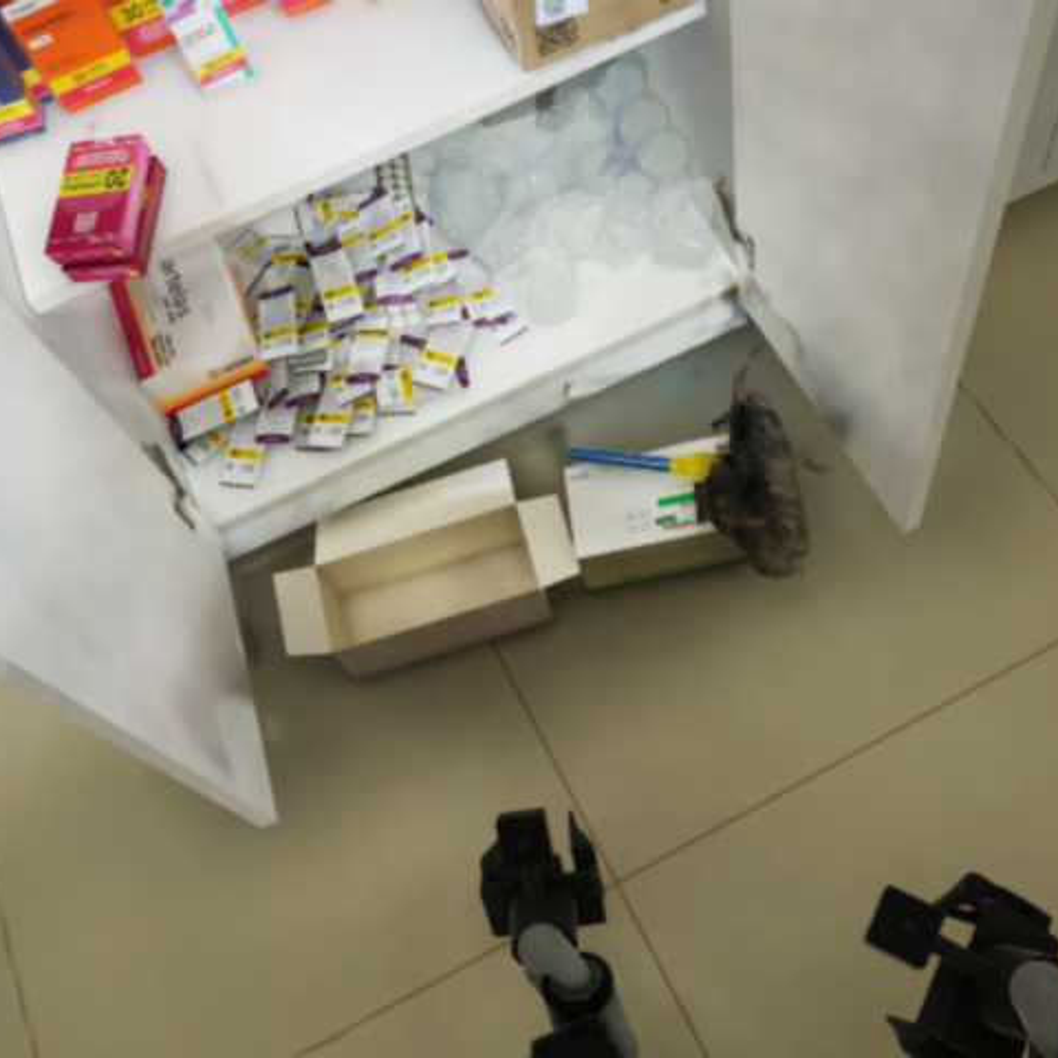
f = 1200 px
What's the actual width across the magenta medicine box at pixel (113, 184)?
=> 74 millimetres
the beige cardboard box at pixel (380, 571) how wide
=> 197 millimetres
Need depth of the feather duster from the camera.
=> 1175 millimetres
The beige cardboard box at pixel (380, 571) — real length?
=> 316 millimetres
